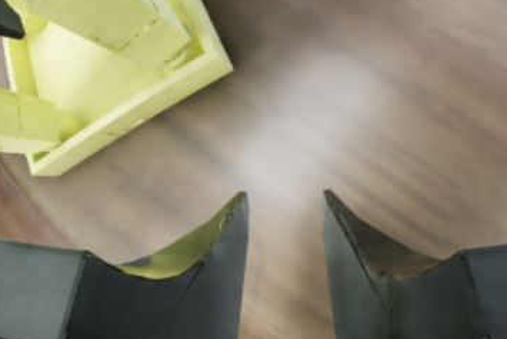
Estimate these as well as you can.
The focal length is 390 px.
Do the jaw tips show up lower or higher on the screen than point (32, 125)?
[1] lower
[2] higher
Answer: [1]
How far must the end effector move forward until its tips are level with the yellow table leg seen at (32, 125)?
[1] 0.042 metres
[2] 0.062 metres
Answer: [2]
